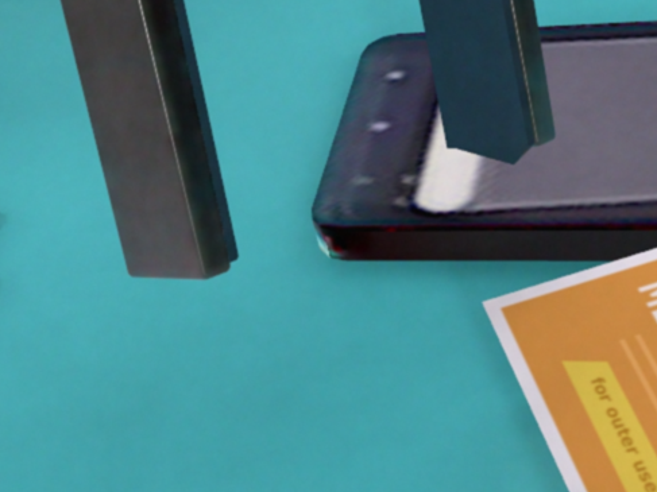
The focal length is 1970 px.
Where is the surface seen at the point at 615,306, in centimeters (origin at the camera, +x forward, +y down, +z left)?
(35.1, 1.1, -5.1)

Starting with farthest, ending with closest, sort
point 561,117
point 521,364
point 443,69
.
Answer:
point 561,117 → point 443,69 → point 521,364

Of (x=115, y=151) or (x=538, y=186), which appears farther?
(x=538, y=186)

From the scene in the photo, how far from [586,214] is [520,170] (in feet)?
0.075

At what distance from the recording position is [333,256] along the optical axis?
431 millimetres

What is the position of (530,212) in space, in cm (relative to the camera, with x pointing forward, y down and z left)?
(41.6, -0.7, -4.3)

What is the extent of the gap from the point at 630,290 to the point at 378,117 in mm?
116

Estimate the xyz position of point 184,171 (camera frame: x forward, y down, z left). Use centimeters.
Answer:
(30.2, -1.1, 2.2)

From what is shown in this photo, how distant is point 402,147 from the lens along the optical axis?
44.3 cm

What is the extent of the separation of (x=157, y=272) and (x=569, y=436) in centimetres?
7.5

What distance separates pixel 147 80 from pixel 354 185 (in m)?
0.141

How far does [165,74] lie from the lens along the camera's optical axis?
0.299 m

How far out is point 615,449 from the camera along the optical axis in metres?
0.324

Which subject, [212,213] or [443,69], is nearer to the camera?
[212,213]

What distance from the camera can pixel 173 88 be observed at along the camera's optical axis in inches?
11.82

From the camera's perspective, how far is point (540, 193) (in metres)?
0.420

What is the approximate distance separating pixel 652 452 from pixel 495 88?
3.02 inches

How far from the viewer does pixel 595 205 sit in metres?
0.413

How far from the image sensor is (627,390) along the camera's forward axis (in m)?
0.334

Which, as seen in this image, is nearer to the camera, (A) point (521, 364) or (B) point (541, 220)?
(A) point (521, 364)

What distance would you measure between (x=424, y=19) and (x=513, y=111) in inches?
1.00

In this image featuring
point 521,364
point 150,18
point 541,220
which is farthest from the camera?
point 541,220

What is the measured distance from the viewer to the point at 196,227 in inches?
11.96
